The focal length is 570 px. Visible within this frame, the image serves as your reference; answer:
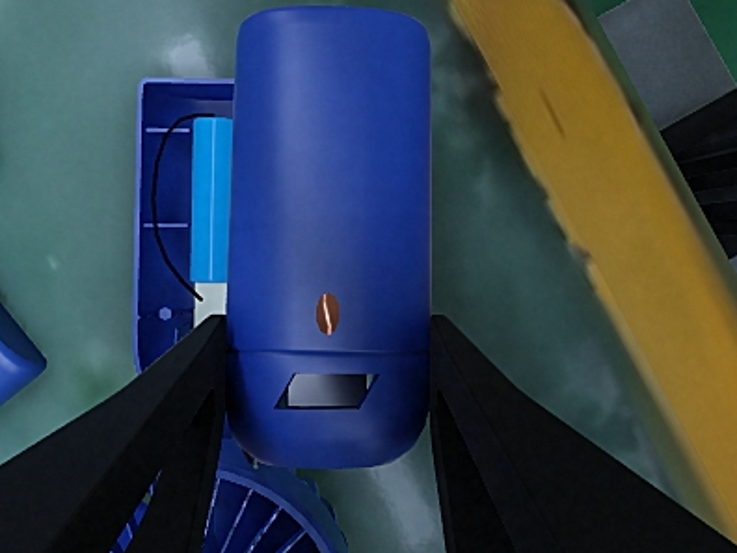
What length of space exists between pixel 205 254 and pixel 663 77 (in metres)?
0.71

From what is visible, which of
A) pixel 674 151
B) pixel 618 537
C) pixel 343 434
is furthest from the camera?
pixel 674 151

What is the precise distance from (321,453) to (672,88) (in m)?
0.74

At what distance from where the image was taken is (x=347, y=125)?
0.11 metres

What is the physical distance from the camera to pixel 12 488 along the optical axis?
6.0cm

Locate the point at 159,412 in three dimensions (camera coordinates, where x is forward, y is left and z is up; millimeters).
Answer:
(78, 28, -18)

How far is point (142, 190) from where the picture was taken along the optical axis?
0.16 meters

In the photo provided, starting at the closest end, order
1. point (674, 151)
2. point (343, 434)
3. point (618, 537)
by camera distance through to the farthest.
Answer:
point (618, 537), point (343, 434), point (674, 151)

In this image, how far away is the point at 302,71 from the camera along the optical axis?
10.8cm

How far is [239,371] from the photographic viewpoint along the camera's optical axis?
110 mm

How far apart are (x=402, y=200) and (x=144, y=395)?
58mm

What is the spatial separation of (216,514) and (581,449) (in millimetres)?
128

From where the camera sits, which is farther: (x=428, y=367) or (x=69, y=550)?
(x=428, y=367)

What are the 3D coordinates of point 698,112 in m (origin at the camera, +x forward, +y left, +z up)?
(0.612, -0.358, 0.181)

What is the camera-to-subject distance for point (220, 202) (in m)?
0.16

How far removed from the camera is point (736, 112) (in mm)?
609

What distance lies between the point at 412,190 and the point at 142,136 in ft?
0.30

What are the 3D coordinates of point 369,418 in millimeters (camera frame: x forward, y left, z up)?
(109, 0, -26)

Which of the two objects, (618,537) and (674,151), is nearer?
(618,537)

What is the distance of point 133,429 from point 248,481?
0.250ft

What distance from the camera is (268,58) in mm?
109

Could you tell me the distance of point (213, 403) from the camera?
0.351 feet

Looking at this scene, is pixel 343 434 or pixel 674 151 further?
pixel 674 151
